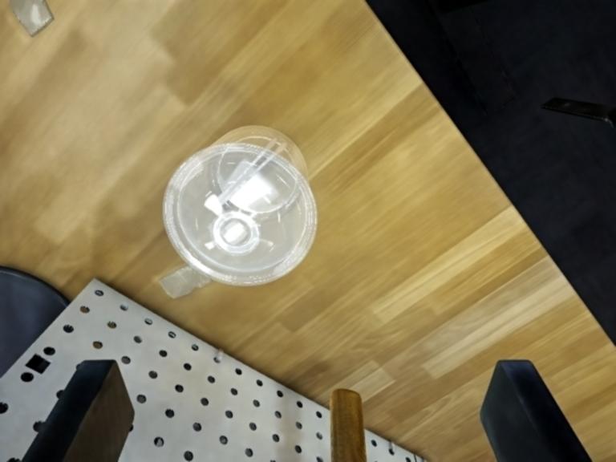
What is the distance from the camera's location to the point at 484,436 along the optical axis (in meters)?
0.463

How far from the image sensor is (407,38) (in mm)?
959

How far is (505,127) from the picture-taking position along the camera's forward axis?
104.8cm

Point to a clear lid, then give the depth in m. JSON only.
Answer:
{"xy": [266, 198], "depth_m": 0.224}

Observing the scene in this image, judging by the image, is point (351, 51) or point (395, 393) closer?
point (351, 51)

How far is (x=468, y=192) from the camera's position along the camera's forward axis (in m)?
0.341

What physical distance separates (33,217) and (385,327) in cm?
34.0

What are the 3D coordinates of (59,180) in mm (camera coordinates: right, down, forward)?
(-209, -42, 333)

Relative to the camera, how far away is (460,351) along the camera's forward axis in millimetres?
412

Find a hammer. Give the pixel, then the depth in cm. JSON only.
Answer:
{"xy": [353, 427], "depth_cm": 32.4}

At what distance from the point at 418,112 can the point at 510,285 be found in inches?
7.55

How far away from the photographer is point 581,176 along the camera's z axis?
43.47 inches

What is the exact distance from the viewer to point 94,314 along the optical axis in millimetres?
339

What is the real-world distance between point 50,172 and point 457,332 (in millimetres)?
402

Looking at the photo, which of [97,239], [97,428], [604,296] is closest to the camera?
[97,428]

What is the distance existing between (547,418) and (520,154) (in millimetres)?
1159

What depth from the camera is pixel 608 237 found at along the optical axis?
118.3 centimetres

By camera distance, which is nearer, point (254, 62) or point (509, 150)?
point (254, 62)

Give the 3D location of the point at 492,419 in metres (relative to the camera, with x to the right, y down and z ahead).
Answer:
(0.043, 0.044, 0.092)
